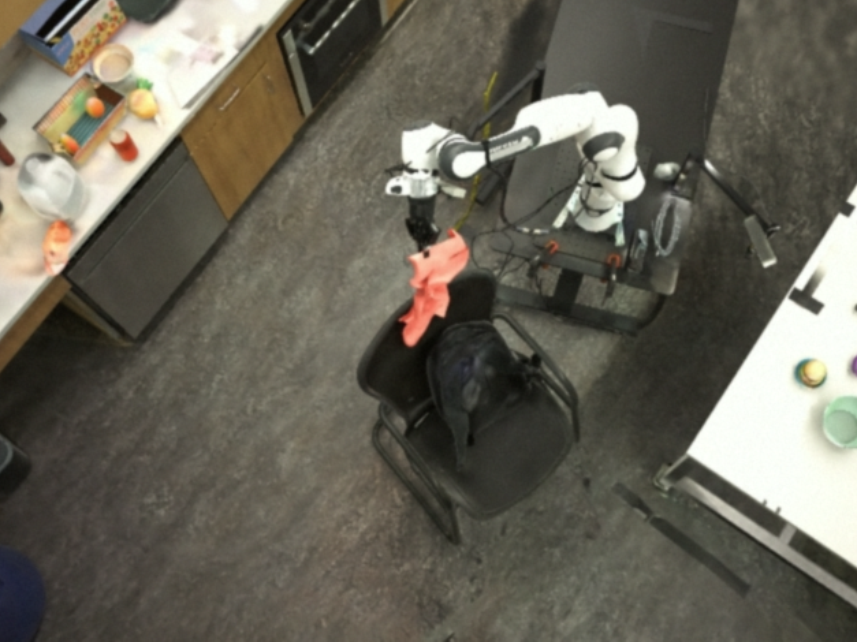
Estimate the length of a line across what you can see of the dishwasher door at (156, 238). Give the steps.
True size ≈ 59.6 cm
Edges: (98, 306), (204, 182)
Size in the image = √((204 - 98)² + (306 - 182)²) = 163 px
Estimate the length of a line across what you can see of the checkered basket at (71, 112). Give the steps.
True size ≈ 19.0 cm
Edges: (59, 98), (105, 137)
Size in the image = √((105 - 59)² + (137 - 98)²) = 60 px
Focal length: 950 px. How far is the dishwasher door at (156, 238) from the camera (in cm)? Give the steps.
Distance from the camera = focal length × true size / size in the image = 950 × 59.6 / 163 = 347.4 cm
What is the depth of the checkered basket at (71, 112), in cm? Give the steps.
Distance from the camera = focal length × true size / size in the image = 950 × 19.0 / 60 = 300.8 cm
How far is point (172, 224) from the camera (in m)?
3.52
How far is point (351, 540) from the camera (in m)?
3.59
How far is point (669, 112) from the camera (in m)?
3.31
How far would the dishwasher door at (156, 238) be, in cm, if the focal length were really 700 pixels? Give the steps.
Distance from the camera = focal length × true size / size in the image = 700 × 59.6 / 163 = 256.0 cm
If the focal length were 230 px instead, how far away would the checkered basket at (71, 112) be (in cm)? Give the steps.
Distance from the camera = focal length × true size / size in the image = 230 × 19.0 / 60 = 72.8 cm
